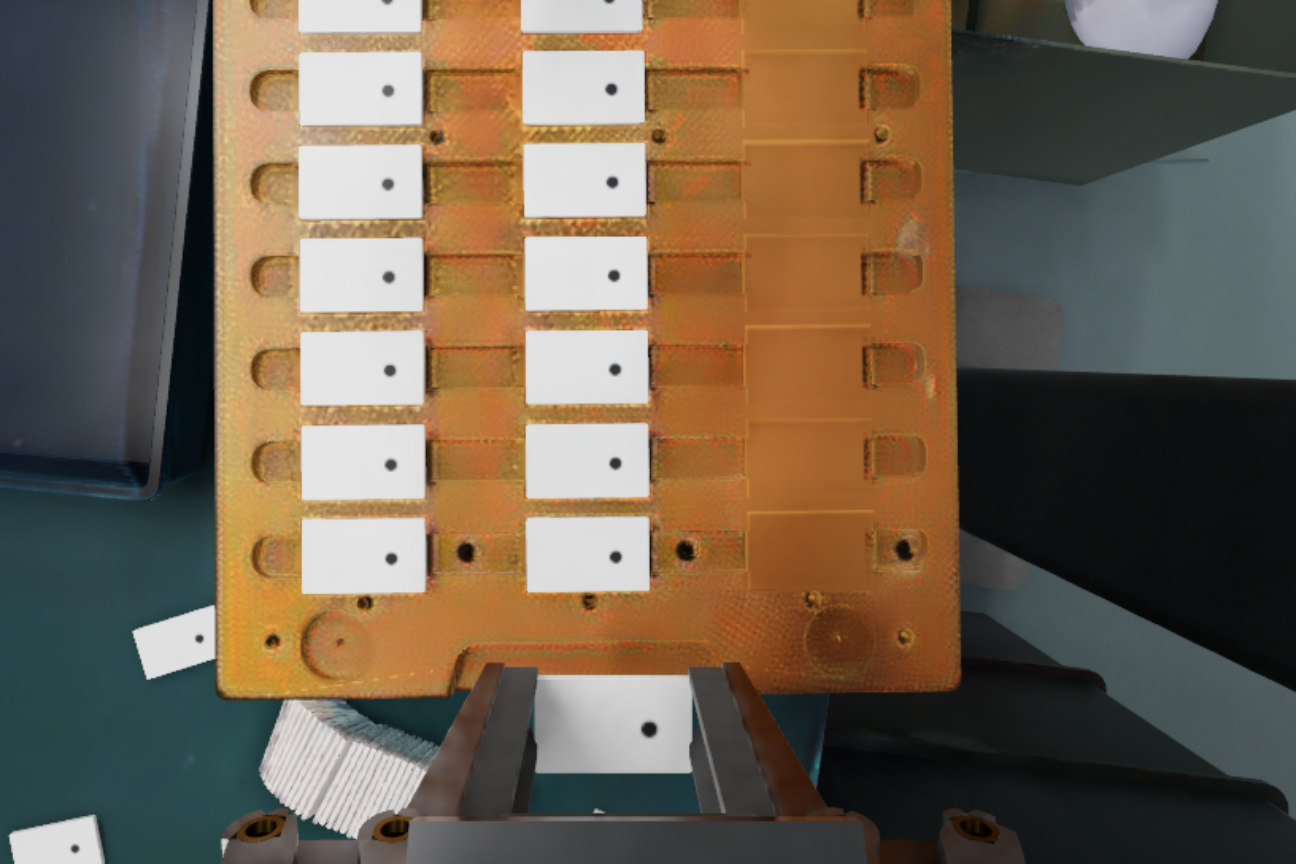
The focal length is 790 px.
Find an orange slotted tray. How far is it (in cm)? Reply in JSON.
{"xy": [850, 464], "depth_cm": 23.0}
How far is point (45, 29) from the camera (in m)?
0.331
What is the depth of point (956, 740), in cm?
72.1
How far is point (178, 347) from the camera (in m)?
0.301
